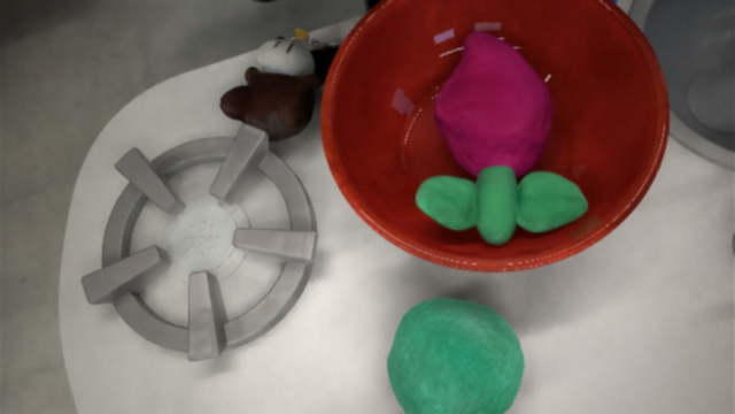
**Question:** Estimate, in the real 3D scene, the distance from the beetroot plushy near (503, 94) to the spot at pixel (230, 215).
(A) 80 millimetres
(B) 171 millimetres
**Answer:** (B) 171 millimetres

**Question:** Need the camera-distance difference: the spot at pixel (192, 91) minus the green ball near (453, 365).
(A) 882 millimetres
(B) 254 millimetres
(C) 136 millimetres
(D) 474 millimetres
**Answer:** (C) 136 millimetres

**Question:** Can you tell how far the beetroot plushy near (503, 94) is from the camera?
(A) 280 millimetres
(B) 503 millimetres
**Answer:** (A) 280 millimetres

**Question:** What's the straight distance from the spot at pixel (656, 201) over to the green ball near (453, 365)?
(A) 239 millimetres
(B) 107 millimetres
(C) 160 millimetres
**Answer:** (C) 160 millimetres

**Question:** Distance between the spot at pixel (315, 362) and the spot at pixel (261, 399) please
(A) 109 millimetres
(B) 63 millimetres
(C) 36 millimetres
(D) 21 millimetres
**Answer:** (C) 36 millimetres

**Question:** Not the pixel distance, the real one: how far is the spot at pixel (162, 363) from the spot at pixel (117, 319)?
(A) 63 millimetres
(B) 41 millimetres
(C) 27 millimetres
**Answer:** (B) 41 millimetres

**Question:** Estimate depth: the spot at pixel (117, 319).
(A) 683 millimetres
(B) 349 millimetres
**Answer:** (B) 349 millimetres

